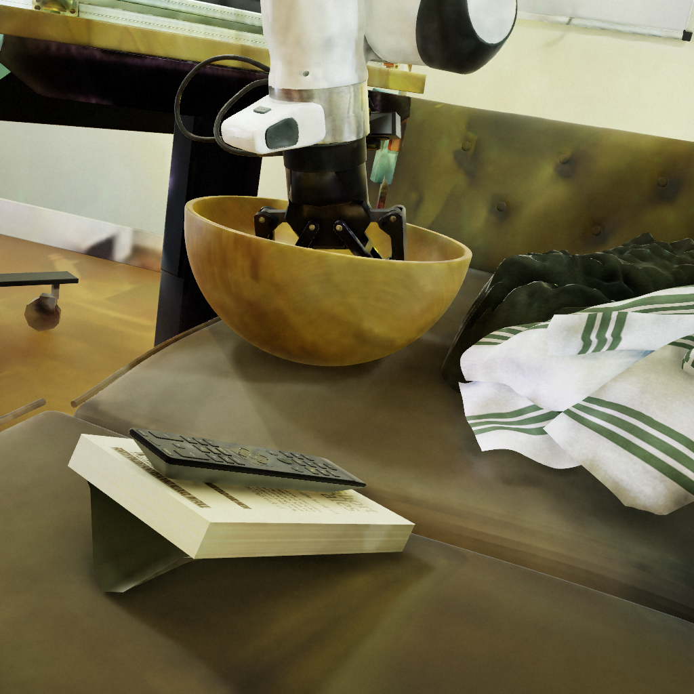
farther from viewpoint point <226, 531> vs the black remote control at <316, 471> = black remote control at <316, 471>
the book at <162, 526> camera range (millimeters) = 451
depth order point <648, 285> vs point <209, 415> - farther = point <648, 285>
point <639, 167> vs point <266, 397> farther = point <639, 167>
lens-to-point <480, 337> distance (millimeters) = 841
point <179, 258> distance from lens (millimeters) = 1070
